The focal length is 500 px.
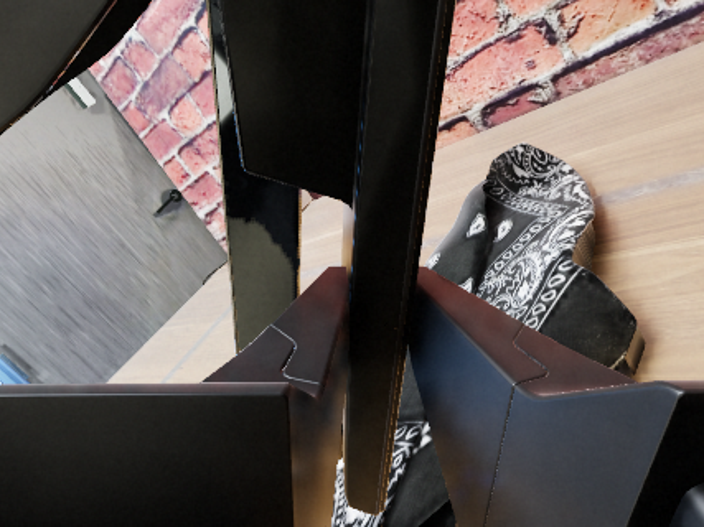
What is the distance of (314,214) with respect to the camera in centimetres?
88.7

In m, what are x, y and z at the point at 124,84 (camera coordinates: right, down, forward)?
(-0.471, -0.370, 1.021)

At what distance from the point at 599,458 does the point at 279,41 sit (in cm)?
6.4

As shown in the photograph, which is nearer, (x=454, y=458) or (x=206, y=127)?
(x=454, y=458)

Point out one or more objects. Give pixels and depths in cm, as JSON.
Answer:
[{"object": "black stapler", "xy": [323, 89], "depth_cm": 7.5}]

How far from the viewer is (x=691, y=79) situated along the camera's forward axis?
1.570 feet

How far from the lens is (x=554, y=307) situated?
0.294 meters

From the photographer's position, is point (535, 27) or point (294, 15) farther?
point (535, 27)

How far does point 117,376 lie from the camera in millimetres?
799

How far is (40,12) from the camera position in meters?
0.062

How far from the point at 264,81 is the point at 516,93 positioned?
0.655 meters

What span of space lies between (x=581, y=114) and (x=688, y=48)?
0.118 m

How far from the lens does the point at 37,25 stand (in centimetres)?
6.3

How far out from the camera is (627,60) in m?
0.582

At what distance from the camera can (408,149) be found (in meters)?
0.073

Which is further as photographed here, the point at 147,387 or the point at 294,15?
the point at 294,15

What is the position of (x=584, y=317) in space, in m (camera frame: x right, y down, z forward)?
(0.127, 0.029, 0.281)

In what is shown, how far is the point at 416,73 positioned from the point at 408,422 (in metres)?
0.274
